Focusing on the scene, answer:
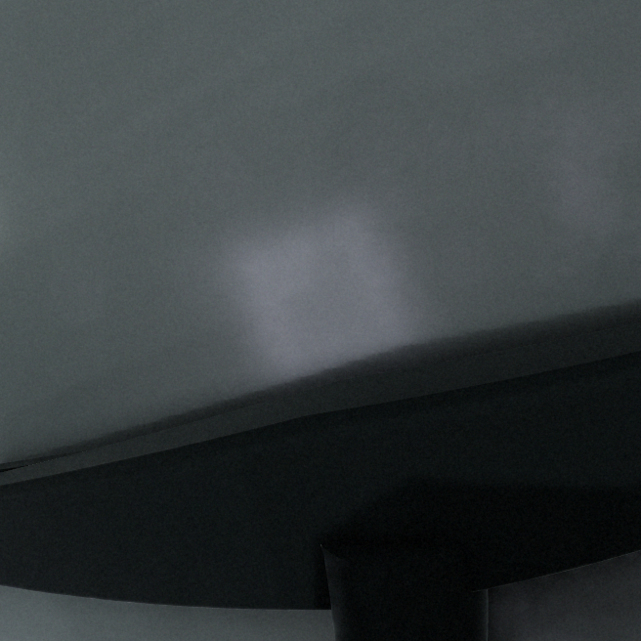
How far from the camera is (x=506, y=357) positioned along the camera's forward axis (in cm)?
11.8

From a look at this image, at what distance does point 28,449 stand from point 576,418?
17.0 cm

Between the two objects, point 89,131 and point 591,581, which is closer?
point 591,581

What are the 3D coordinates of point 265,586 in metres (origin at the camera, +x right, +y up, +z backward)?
(-0.014, -0.059, -0.130)

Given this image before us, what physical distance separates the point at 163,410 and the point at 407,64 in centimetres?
10.9

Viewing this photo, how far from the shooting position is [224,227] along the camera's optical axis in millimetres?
149

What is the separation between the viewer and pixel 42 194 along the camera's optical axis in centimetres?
16.8

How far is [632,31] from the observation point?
0.357 feet

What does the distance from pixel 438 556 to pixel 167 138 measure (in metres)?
0.114

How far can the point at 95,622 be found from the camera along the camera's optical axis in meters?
0.202

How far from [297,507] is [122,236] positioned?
8.5cm

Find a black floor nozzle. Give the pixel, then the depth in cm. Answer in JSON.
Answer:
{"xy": [535, 495], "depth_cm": 10.5}

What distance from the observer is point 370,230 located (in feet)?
0.450

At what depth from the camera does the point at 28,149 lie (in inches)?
6.56

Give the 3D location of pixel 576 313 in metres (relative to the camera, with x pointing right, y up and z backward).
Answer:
(0.054, 0.001, -0.126)

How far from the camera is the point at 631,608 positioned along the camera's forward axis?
0.135 meters
